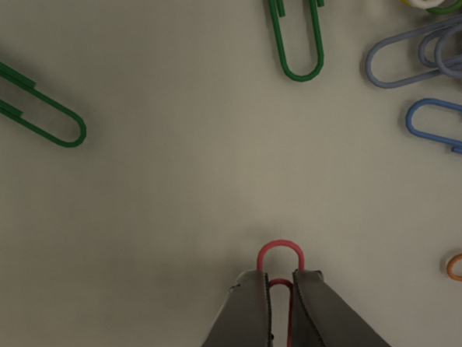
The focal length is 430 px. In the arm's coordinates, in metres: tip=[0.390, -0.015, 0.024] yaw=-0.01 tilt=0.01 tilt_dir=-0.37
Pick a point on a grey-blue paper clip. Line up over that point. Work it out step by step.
Grey-blue paper clip: at (418, 77)
Spot straight below the gripper: (274, 260)
Error right in the picture ≈ 0.022 m
Error up in the picture ≈ 0.038 m
Picture right, in the arm's axes = (cos(yaw), sin(yaw)) = (cos(-0.01), sin(-0.01)) = (1.000, -0.010)
Picture up, in the arm's axes = (-sin(yaw), cos(yaw)) = (0.010, 1.000)
Move = error right × picture right + error up × picture up = 0.022 × (1.000, -0.010) + 0.038 × (0.010, 1.000) = (0.022, 0.038) m
Target = tip + move = (0.390, -0.015) + (0.022, 0.038) = (0.412, 0.023) m
Distance to move = √(0.022² + 0.038²) = 0.044 m
Already lined up (within 0.02 m)? 0.044 ≥ 0.02, so no
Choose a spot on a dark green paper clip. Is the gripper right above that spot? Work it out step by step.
Dark green paper clip: at (2, 108)
Spot straight below the gripper: (274, 260)
Error right in the picture ≈ -0.046 m
Error up in the picture ≈ 0.033 m
Picture right, in the arm's axes = (cos(yaw), sin(yaw)) = (cos(-0.01), sin(-0.01)) = (1.000, -0.010)
Picture up, in the arm's axes = (-sin(yaw), cos(yaw)) = (0.010, 1.000)
Move = error right × picture right + error up × picture up = -0.046 × (1.000, -0.010) + 0.033 × (0.010, 1.000) = (-0.046, 0.033) m
Target = tip + move = (0.390, -0.015) + (-0.046, 0.033) = (0.344, 0.018) m
Distance to move = √((-0.046)² + 0.033²) = 0.057 m
Lined up (within 0.02 m)? 0.057 ≥ 0.02, so no
